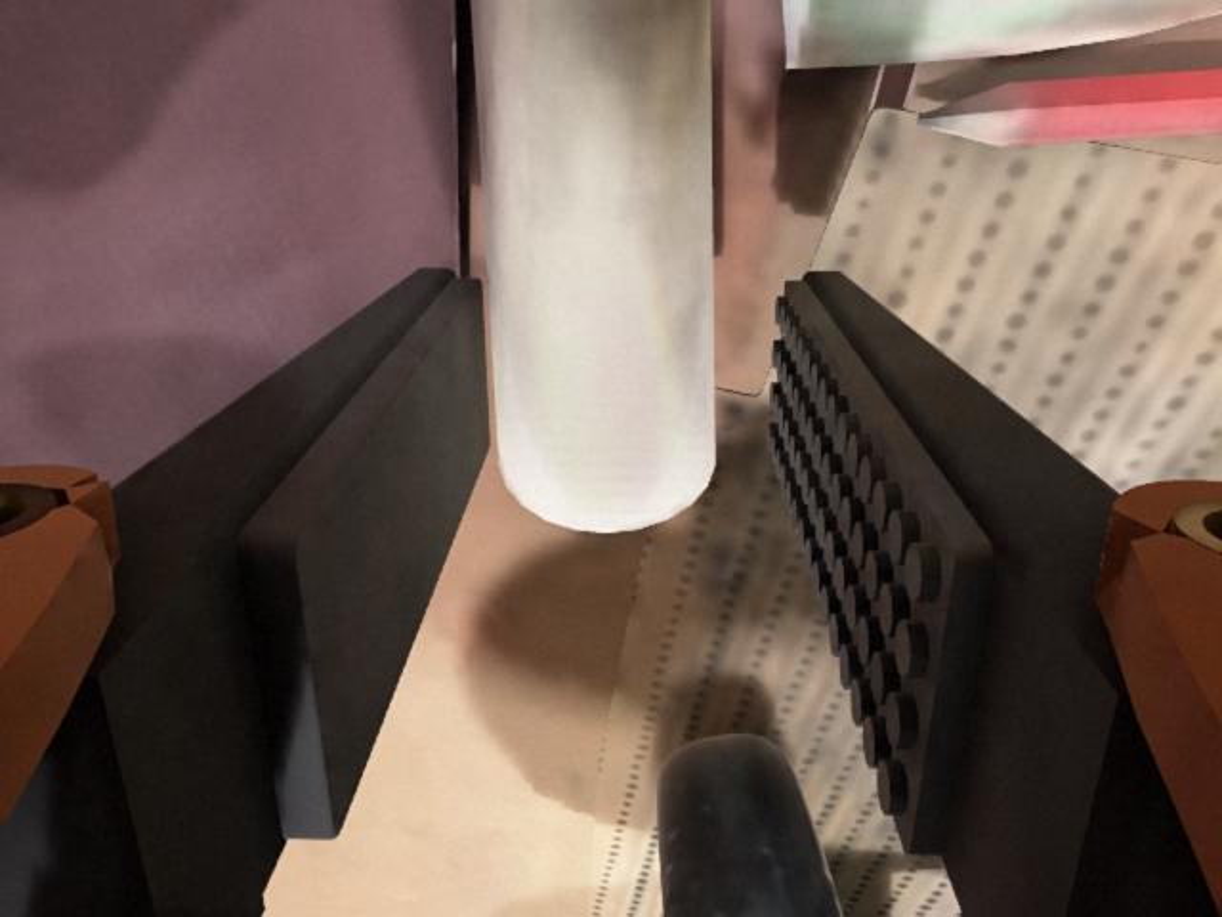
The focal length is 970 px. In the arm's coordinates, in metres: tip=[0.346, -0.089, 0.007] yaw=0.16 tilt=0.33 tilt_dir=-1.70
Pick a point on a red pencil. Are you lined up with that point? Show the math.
Red pencil: pixel (1154, 107)
Where the gripper would land: (639, 307)
Gap right in the picture ≈ 0.056 m
Gap up in the picture ≈ 0.022 m
Picture right, in the arm's axes = (cos(yaw), sin(yaw)) = (cos(0.16), sin(0.16)) = (0.987, 0.159)
Picture up, in the arm's axes = (-sin(yaw), cos(yaw)) = (-0.159, 0.987)
Move = gap right * picture right + gap up * picture up = 0.056 * (0.987, 0.159) + 0.022 * (-0.159, 0.987) = (0.052, 0.031) m
New position = tip + move = (0.346, -0.089) + (0.052, 0.031) = (0.398, -0.058) m
Length of the move = sqrt(0.052^2 + 0.031^2) = 0.061 m
Lined up (within 0.02 m)? 0.061 >= 0.02, so no
